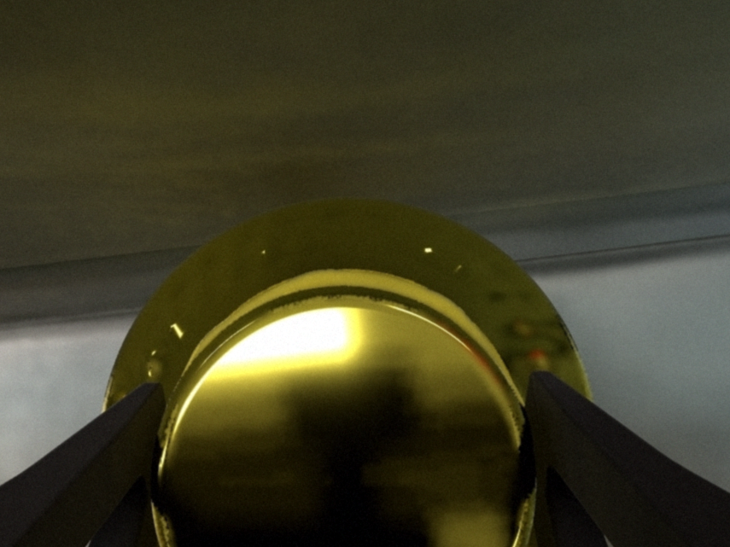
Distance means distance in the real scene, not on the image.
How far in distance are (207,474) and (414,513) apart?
0.087 feet

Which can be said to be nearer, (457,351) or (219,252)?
(457,351)

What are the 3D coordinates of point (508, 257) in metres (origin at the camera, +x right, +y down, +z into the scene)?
(0.031, -0.003, 0.155)

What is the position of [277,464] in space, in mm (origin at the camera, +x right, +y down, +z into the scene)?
(-11, 24, 90)

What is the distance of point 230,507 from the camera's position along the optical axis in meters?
0.09

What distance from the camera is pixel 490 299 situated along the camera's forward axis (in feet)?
0.48

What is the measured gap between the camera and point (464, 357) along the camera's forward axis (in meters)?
0.09

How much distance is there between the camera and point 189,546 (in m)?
0.09

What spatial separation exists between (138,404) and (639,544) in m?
0.07

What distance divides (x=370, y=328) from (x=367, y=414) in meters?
0.01

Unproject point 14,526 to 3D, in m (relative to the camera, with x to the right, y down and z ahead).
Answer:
(-0.035, 0.025, 0.070)

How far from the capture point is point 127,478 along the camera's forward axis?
0.10 m

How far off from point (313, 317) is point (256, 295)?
48mm

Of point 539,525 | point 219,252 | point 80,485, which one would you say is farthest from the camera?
point 219,252

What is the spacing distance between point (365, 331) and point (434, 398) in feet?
0.04

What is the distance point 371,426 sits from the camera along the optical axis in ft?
0.30

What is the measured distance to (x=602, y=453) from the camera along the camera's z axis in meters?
0.08

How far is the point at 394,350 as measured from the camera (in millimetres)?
93

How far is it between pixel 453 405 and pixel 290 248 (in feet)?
0.21

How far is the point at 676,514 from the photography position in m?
0.07

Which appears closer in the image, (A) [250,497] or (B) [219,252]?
(A) [250,497]

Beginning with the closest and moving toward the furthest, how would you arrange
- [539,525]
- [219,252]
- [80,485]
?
[80,485]
[539,525]
[219,252]
